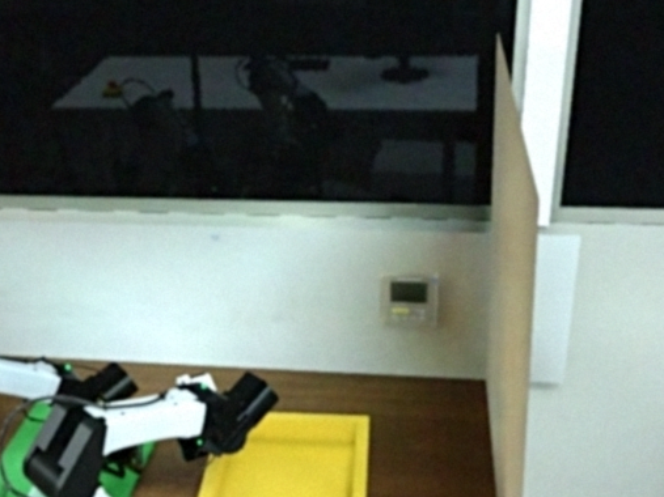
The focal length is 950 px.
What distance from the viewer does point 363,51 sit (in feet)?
6.090

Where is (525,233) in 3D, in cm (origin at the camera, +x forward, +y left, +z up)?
(124.7, -24.7, 1.9)

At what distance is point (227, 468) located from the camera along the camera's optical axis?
1828mm

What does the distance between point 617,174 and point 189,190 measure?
868mm

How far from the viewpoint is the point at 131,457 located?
171.0 centimetres

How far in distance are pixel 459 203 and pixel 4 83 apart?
3.199ft

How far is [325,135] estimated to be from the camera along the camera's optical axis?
76.37 inches

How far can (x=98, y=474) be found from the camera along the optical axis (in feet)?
4.035

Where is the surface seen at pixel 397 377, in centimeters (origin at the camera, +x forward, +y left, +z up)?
(211.2, -14.2, -28.4)

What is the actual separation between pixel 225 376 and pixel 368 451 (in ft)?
1.333

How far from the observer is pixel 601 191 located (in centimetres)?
194.1

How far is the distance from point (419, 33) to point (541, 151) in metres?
0.328

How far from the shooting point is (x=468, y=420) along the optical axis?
197.2cm

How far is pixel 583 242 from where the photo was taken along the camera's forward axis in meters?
1.987

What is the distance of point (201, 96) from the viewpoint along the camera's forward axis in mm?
1926

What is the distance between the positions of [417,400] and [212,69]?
0.809 metres

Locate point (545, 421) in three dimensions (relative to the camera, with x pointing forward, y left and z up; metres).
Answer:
(2.194, -0.479, -0.392)
